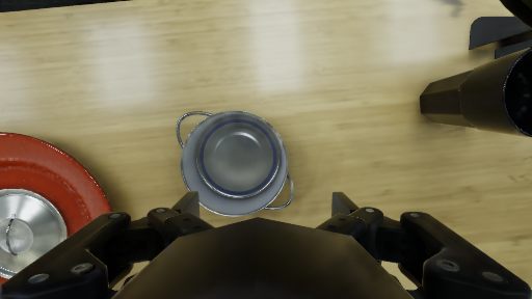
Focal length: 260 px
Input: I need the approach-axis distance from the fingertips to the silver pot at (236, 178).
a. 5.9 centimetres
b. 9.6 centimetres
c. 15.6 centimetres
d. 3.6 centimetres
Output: c
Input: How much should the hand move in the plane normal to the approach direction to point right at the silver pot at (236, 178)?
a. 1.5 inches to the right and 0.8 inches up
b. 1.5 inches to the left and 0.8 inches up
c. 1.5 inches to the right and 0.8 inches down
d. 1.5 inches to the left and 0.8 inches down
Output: d
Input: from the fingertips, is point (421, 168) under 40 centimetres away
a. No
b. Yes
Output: b
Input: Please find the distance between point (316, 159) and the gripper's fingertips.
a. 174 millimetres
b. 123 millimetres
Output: a
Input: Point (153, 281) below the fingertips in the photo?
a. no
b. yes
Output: b
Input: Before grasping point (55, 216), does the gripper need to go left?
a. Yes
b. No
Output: a
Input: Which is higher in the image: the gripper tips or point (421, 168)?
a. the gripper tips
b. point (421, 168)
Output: b
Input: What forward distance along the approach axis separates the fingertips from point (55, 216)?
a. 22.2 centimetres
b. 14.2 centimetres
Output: b
